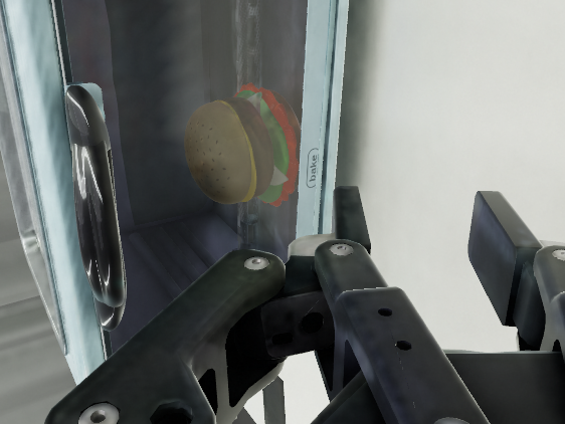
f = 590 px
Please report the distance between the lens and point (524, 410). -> 8.6 centimetres
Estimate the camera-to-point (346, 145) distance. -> 41.6 centimetres
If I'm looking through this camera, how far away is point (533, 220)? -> 29.1 centimetres
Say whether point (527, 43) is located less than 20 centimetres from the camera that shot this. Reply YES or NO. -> NO
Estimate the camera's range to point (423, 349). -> 8.8 centimetres
